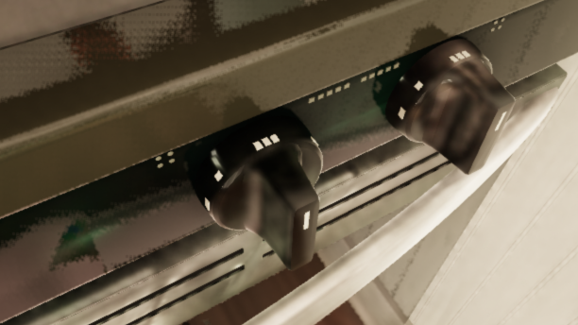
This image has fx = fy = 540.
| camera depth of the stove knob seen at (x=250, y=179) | 20 cm. |
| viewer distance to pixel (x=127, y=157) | 16 cm. |
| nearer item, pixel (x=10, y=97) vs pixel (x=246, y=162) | Pixel (x=10, y=97). |
